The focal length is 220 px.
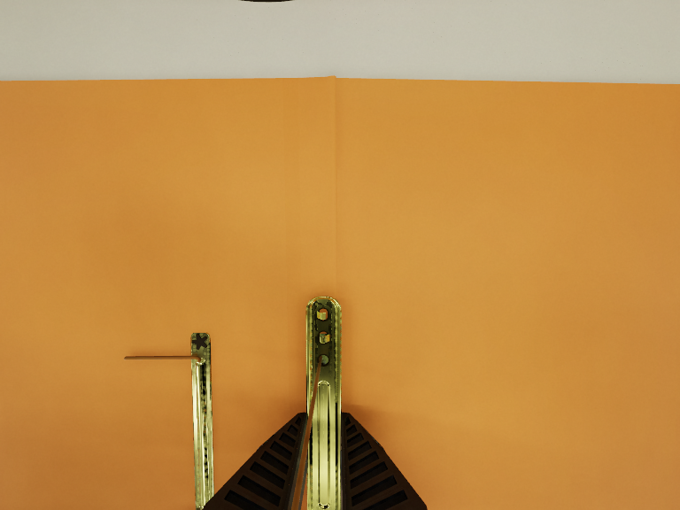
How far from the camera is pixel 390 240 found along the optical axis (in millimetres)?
105

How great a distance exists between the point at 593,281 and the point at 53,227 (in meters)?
0.258

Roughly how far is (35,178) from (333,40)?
0.153m

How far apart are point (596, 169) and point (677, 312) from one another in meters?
0.080

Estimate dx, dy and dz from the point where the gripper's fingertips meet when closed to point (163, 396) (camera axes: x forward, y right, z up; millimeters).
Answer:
(7, -80, 17)

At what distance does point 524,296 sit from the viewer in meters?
0.106

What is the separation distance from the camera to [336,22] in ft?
0.331

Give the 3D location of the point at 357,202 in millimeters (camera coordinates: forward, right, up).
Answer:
(104, 8, 25)

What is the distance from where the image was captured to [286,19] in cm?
10.1

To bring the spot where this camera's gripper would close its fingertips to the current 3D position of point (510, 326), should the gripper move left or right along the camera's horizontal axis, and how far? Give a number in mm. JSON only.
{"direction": "right", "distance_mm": 90}

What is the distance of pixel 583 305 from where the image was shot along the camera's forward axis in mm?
106

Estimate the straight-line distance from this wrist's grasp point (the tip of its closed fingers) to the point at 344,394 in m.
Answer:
0.022

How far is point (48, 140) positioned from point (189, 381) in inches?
5.15

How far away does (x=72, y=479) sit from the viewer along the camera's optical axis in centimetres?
11.3

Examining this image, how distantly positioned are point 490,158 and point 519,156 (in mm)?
13

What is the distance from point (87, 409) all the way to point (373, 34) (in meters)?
0.227

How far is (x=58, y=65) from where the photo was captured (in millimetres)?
102

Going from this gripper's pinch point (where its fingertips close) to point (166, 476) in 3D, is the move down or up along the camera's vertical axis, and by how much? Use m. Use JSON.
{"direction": "down", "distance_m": 0.025}

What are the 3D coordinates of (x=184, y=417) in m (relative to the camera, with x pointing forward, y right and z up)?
(0.111, -0.077, -0.081)

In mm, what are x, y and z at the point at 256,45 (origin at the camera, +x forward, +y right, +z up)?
(102, -38, 96)

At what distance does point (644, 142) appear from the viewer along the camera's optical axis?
102 mm

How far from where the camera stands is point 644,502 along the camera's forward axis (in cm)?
11.2
